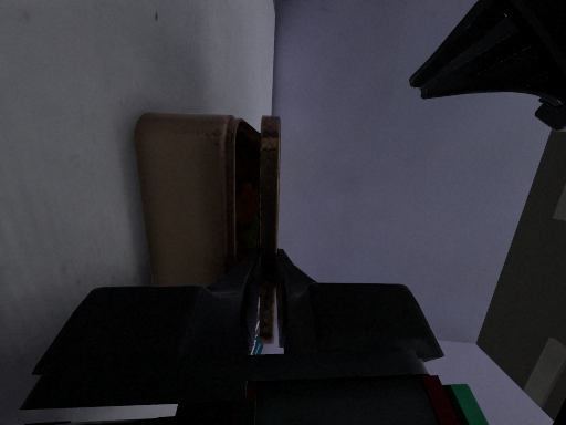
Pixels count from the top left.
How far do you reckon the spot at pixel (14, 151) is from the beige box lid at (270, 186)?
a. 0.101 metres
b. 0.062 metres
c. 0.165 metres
a. 0.101 metres
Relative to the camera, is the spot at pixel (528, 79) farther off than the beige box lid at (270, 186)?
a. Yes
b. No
a. Yes
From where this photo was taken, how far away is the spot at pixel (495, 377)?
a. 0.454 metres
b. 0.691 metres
b. 0.691 metres
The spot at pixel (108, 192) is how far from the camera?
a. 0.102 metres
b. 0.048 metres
a. 0.102 metres
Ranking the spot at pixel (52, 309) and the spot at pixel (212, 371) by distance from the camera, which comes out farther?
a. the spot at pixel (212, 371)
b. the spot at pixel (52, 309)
b. the spot at pixel (52, 309)
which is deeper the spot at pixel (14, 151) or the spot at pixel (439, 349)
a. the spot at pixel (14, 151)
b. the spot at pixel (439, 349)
a. the spot at pixel (14, 151)
